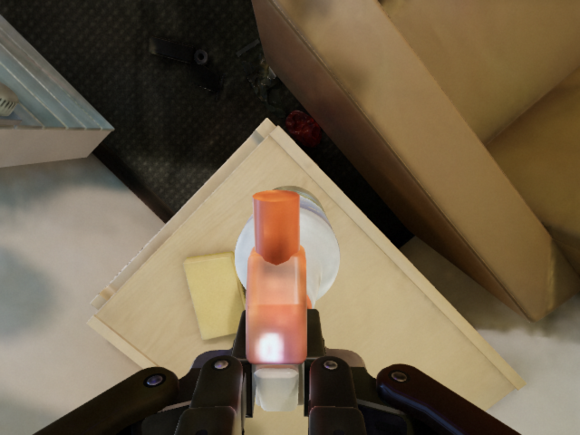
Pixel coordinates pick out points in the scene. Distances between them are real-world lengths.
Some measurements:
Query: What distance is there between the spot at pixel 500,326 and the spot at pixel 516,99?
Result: around 46.4 cm
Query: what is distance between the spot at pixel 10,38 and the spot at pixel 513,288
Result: around 123.9 cm
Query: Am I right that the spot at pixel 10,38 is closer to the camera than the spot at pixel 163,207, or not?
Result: yep
